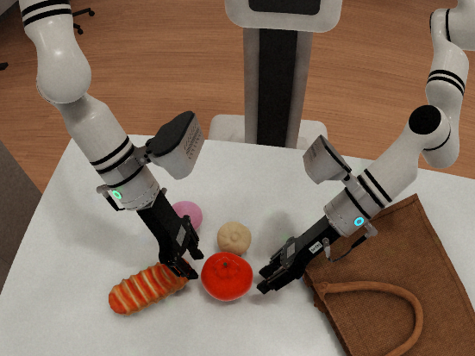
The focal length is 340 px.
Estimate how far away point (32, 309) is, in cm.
58.6
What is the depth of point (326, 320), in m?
0.519
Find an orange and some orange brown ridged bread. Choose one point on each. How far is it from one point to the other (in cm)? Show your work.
Orange: pixel (229, 275), depth ≈ 50.3 cm
Orange brown ridged bread: pixel (128, 294), depth ≈ 54.9 cm
Difference in the image plane ≈ 16.7 cm
Depth difference = 54.9 − 50.3 = 4.6 cm
Straight-line distance = √(difference in the image plane² + depth difference²) = √(16.7² + 4.6²) = 17.3 cm
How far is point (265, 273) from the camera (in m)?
0.537
